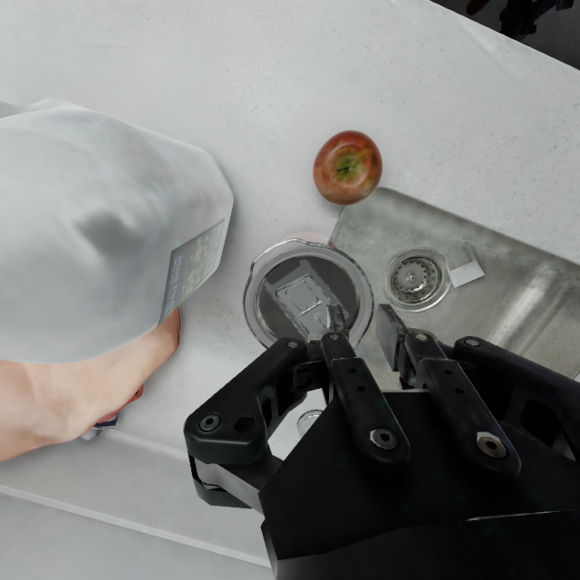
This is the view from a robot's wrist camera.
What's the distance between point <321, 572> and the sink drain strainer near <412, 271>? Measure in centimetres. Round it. My estimate is 53 cm.
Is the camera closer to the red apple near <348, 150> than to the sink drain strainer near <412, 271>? yes
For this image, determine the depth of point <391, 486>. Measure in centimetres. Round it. It's 6 cm away.
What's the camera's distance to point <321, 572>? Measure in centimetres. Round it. I'd estimate 4 cm.
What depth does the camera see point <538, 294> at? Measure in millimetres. The camera is 473 mm from point <538, 294>.
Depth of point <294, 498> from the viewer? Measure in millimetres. The camera is 63 mm from point <294, 498>.
